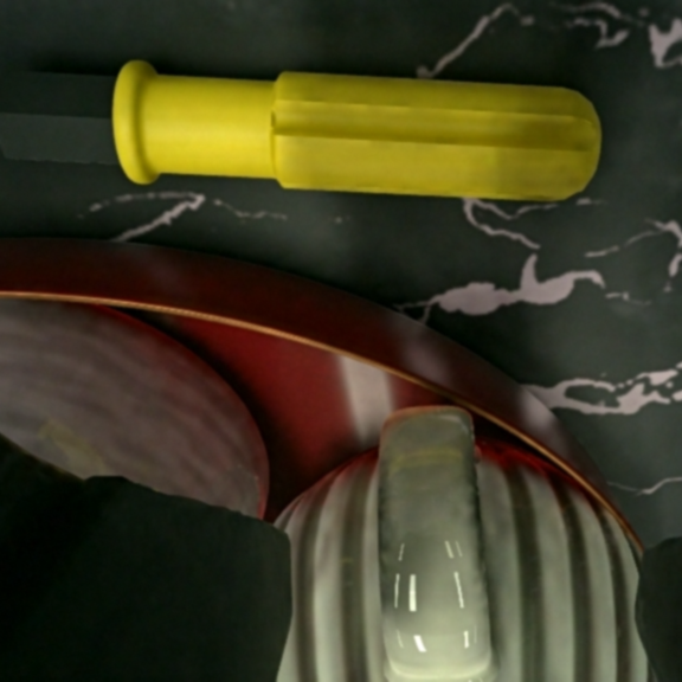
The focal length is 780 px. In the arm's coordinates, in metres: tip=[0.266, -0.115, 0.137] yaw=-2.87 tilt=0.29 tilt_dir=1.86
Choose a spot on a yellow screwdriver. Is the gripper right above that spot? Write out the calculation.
Yellow screwdriver: pixel (206, 124)
Going straight down, the gripper lands at: (446, 237)
Error right in the image ~ -0.041 m
Error up in the image ~ 0.033 m
Image right, in the arm's axes = (cos(yaw), sin(yaw)) = (cos(-2.87), sin(-2.87)) = (-0.963, -0.268)
Image up, in the arm's axes = (-sin(yaw), cos(yaw)) = (0.268, -0.963)
Move = error right * image right + error up * image up = -0.041 * (-0.963, -0.268) + 0.033 * (0.268, -0.963) = (0.048, -0.021) m
Goal = tip + move = (0.266, -0.115) + (0.048, -0.021) = (0.314, -0.136) m
Distance to move = sqrt(0.048**2 + (-0.021)**2) = 0.052 m
Lined up (within 0.02 m)? 0.052 >= 0.02, so no
